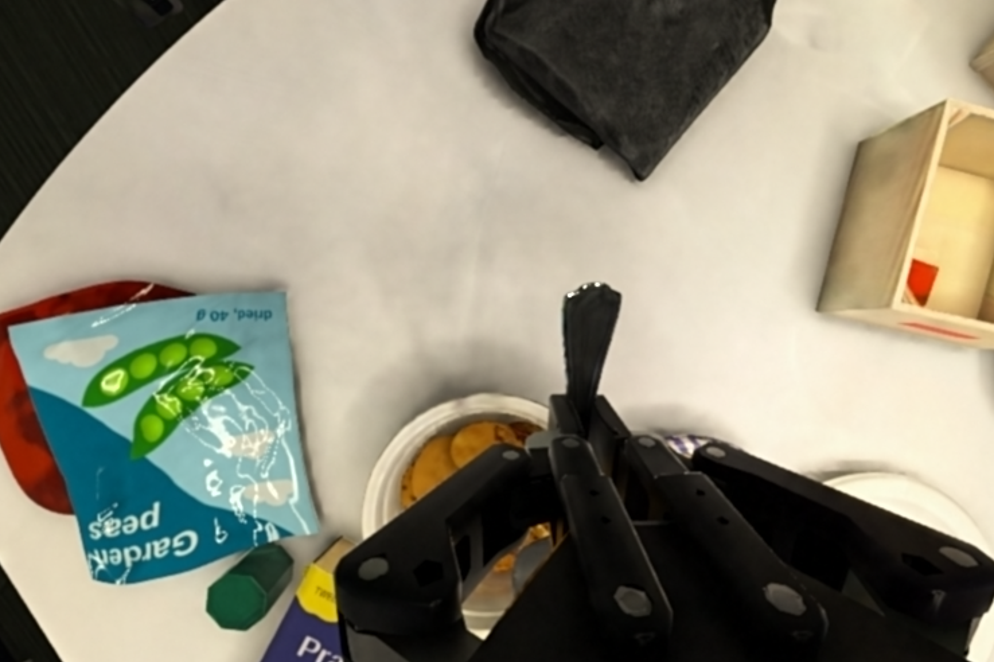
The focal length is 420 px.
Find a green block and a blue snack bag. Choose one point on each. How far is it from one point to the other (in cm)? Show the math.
Green block: at (227, 607), depth ≈ 26.9 cm
Blue snack bag: at (159, 446), depth ≈ 25.9 cm
Difference across the image ≈ 11.3 cm
Depth difference = 26.9 - 25.9 = 1.0 cm
Distance = √(difference across the image² + depth difference²) = √(11.3² + 1.0²) = 11.3 cm
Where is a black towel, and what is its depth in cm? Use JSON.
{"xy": [650, 37], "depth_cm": 26.6}
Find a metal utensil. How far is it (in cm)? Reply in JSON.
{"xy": [583, 333], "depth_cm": 14.4}
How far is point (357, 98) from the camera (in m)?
0.293
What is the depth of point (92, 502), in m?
0.254
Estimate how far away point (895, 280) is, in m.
0.260
